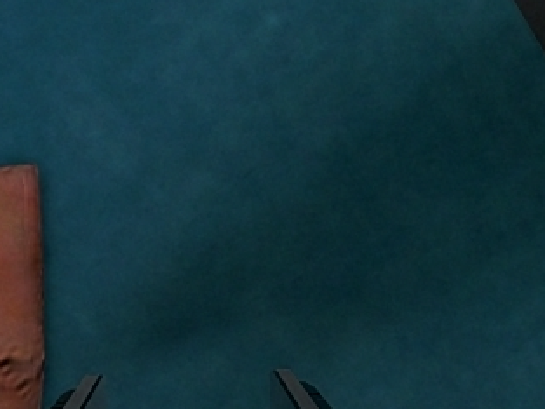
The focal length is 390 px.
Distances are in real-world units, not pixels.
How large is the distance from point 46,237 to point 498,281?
22.0cm

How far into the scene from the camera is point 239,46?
0.627 feet

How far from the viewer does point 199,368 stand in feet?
0.587

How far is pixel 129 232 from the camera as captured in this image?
6.88 inches

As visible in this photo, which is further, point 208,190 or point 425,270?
point 425,270

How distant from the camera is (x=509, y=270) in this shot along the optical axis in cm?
21.6

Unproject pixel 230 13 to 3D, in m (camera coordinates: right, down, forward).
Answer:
(-0.023, -0.083, 0.191)

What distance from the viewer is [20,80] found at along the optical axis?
6.59 inches

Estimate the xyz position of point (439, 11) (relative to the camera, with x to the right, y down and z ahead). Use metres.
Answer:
(0.069, -0.083, 0.213)

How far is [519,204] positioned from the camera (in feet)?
0.717

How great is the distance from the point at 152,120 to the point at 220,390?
134 millimetres

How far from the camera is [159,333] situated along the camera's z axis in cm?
17.5

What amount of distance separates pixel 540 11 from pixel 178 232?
27.5cm

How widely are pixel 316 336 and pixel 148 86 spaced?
143 millimetres

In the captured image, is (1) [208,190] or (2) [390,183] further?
(2) [390,183]

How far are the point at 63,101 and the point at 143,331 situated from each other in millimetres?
113

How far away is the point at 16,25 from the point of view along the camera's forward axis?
0.553ft

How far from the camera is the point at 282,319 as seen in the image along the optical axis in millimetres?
190

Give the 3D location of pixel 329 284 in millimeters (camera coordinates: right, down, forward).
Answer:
(24, 41, 196)

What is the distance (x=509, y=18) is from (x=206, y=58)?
13.8 cm
